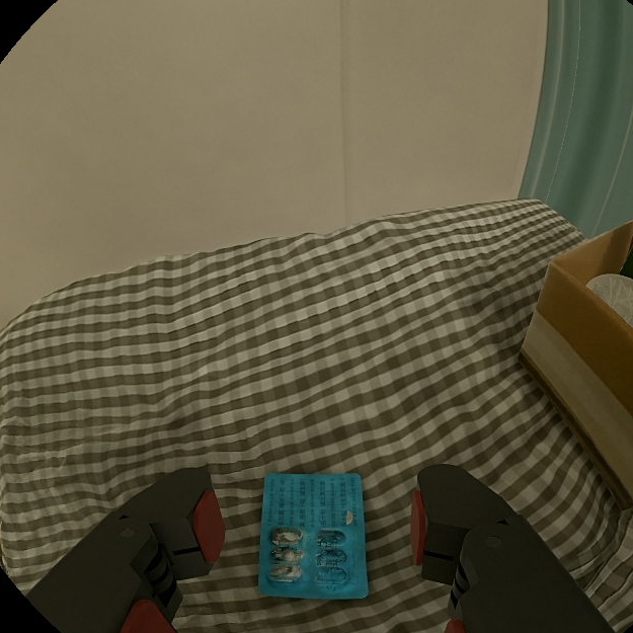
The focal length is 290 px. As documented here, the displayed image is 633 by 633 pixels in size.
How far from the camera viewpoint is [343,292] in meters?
0.270

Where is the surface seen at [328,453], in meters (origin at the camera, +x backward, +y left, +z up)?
(-0.205, -0.008, -0.104)

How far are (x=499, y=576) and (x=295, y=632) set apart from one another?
0.488 ft

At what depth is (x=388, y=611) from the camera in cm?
11.0

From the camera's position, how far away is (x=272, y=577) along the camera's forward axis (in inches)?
5.25

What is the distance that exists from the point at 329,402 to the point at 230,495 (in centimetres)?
11.0

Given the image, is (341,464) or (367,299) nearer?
(341,464)

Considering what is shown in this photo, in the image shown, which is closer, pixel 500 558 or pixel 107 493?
pixel 500 558

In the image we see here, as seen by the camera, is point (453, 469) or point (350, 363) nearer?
point (453, 469)

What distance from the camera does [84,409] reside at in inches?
7.88

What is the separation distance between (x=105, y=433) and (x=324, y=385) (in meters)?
0.201

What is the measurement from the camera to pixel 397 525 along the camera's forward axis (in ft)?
0.537

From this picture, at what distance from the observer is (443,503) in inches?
3.72

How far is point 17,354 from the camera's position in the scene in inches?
7.27

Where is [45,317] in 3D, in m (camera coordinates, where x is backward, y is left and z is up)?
(-0.209, 0.279, -0.002)

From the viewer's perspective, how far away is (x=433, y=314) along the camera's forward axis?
0.246m

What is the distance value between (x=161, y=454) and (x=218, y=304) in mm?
146

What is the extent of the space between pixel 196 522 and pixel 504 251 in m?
0.361

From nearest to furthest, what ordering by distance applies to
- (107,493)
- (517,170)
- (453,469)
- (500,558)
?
(500,558) → (453,469) → (107,493) → (517,170)

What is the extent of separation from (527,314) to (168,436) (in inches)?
14.32

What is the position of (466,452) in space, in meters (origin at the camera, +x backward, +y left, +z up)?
(-0.188, -0.114, -0.106)

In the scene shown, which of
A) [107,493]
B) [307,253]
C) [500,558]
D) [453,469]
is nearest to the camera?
[500,558]

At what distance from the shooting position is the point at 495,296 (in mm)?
248
